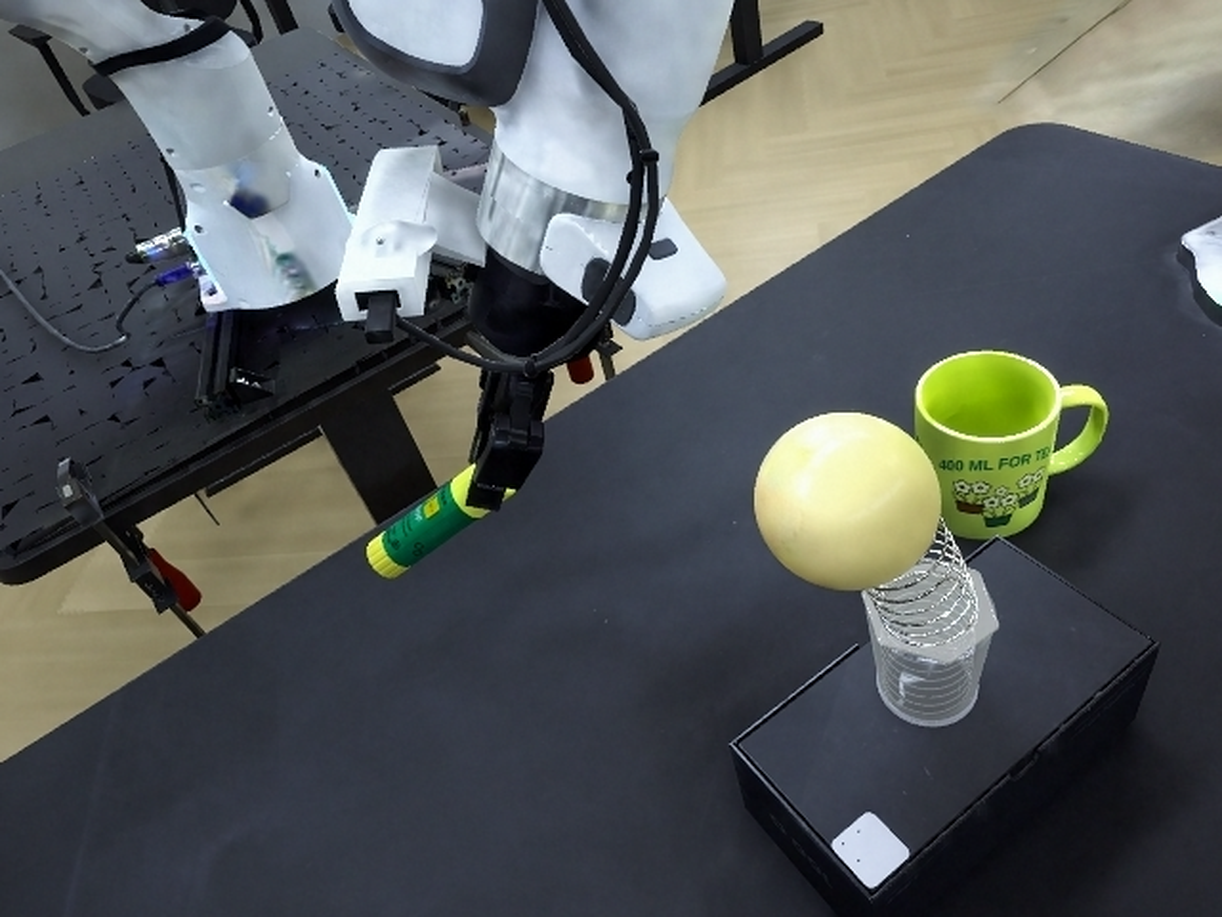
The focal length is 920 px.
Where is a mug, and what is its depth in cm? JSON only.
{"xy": [988, 469], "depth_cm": 56.8}
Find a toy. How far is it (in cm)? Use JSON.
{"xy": [823, 474], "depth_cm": 34.7}
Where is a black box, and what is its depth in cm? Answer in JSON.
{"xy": [877, 803], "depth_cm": 43.5}
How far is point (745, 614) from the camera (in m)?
0.617
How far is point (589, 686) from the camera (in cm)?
60.3
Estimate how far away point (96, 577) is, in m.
1.905
